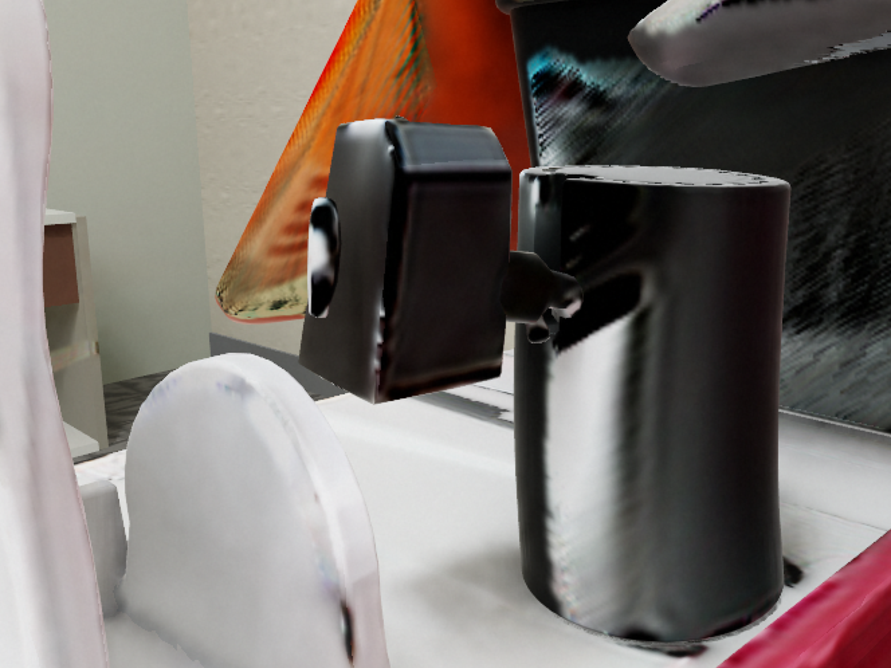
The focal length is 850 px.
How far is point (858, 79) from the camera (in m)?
0.195
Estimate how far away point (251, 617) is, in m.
0.100
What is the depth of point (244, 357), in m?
0.102
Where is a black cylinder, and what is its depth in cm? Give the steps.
Pixel: (679, 357)
Endpoints: (298, 360), (779, 399)
Apparent span = sqrt((779 - 298)^2 + (399 - 360)^2) = 483 px
True span ≈ 7.1 cm
Distance = focal length * true span / apparent span = 850 * 7.1 / 483 = 12.5 cm
